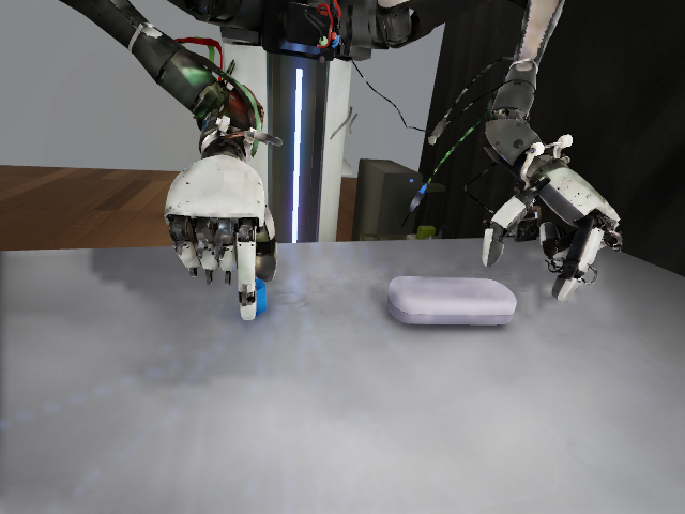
closest to lens, the spot at [225, 19] or the grey purple case seen at [445, 293]:
The grey purple case seen at [445, 293]
sensor-to-spot at [415, 318] distance:
386 mm
Euclidean distance the grey purple case seen at [445, 293] to the spot at [225, 19]:
626 mm
the spot at [617, 268] z distance from camera:
618 mm
3D distance between the spot at [306, 288] and the spot at [181, 246]:
195 mm
